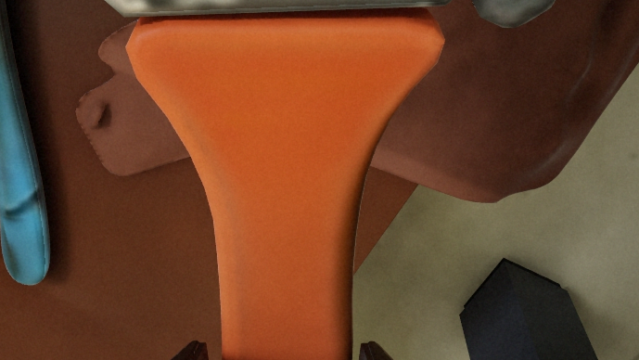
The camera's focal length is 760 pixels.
Q: The surface at column 539, row 354 — depth?
A. 28.6cm B. 42.0cm C. 90.4cm D. 61.6cm
A: B.
Q: The surface at column 575, row 45 — depth?
A. 29.5cm B. 13.3cm C. 9.0cm D. 19.8cm
A: D.
Q: The surface at column 441, row 14 — depth?
A. 9.7cm B. 20.3cm C. 4.6cm
A: B.
Q: The surface at column 497, row 7 — depth?
A. 10.8cm B. 26.2cm C. 6.9cm D. 16.8cm
A: A.
